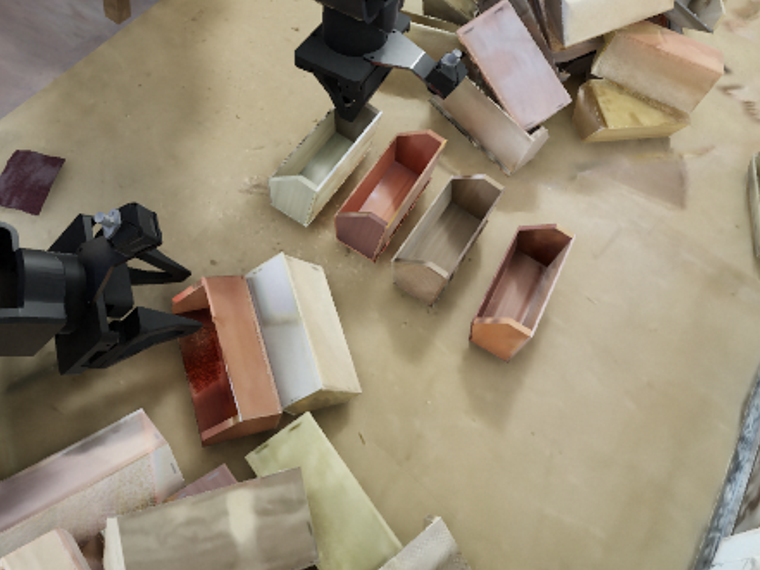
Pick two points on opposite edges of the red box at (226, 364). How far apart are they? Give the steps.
Physical size: about 12.9 cm
Edge pixels: (204, 277), (244, 435)
Size in the image = sqrt((244 - 204)^2 + (435 - 277)^2) = 163 px
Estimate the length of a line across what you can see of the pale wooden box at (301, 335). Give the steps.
Physical size: about 13.1 cm
Edge pixels: (276, 254), (323, 406)
Size in the image = sqrt((323 - 276)^2 + (406 - 254)^2) = 159 px
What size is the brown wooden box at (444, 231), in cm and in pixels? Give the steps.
Physical size: about 13.5 cm
Edge pixels: (406, 292), (483, 173)
Size in the image = sqrt((483 - 406)^2 + (292 - 173)^2) = 142 px
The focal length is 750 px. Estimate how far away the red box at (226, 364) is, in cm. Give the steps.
Depth = focal length * physical size / size in the image = 750 * 12.9 / 163 = 59.4 cm
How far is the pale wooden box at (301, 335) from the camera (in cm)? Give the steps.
Depth = focal length * physical size / size in the image = 750 * 13.1 / 159 = 61.8 cm
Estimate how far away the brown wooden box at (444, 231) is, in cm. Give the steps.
Depth = focal length * physical size / size in the image = 750 * 13.5 / 142 = 71.3 cm
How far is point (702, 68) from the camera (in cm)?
79.1
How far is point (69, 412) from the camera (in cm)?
57.9
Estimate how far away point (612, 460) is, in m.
0.668
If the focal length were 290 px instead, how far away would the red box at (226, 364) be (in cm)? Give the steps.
Depth = focal length * physical size / size in the image = 290 * 12.9 / 163 = 23.0 cm
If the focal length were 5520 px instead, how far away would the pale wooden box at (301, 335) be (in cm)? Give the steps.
Depth = focal length * physical size / size in the image = 5520 * 13.1 / 159 = 454.8 cm
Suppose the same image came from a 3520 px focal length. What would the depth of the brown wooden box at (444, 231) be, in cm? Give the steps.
Depth = focal length * physical size / size in the image = 3520 * 13.5 / 142 = 334.6 cm
